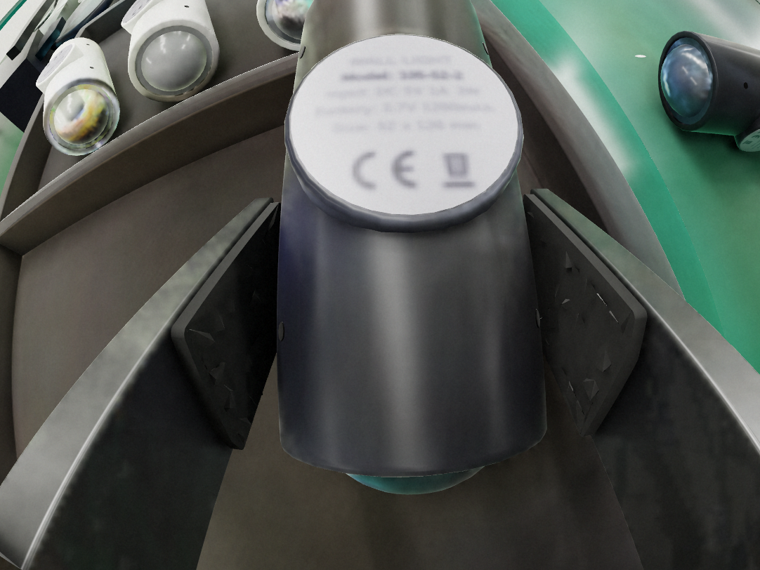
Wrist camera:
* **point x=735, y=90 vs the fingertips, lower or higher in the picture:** Higher
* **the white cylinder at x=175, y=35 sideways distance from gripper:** Left: 11.2 cm
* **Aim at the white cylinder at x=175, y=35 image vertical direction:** Up
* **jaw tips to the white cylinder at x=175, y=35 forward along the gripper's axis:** 10.4 cm
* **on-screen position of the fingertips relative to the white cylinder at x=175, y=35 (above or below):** Below
